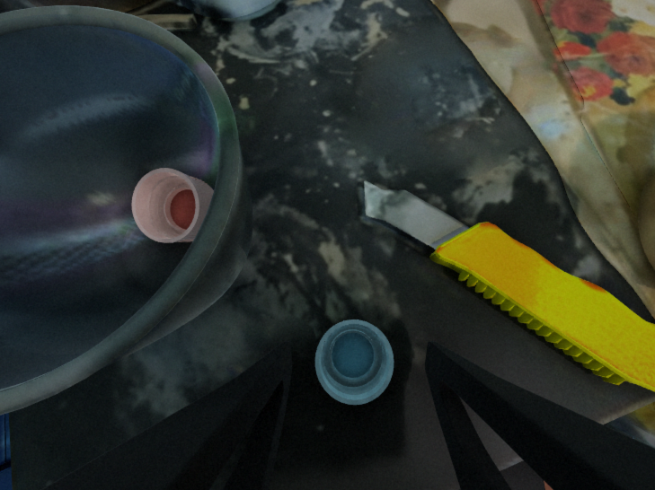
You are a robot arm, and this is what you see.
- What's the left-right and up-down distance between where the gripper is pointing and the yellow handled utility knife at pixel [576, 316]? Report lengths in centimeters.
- Just 9.5cm to the right and 1.3cm up.
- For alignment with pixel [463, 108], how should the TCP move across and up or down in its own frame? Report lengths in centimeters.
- Aligning the claw with pixel [463, 108] in the gripper's own frame takes 6.7cm to the right and 11.1cm up.
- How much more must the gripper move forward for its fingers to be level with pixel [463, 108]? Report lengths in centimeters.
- Pixel [463, 108]: 8.2cm.
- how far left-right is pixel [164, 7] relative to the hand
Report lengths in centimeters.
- Roughly 12.9cm to the left for pixel [164, 7].
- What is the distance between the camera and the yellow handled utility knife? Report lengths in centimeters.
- Estimated at 10.3cm.
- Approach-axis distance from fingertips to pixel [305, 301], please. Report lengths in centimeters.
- I'd say 2.1cm.
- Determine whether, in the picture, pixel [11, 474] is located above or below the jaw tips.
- Pixel [11, 474] appears below the jaw tips in the picture.
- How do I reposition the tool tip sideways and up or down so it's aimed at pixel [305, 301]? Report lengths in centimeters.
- The offset is 2.5cm to the left and 1.3cm up.
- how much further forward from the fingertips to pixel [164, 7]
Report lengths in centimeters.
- Around 12.5cm forward.
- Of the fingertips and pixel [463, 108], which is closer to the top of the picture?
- Pixel [463, 108] is closer to the top edge than the fingertips.
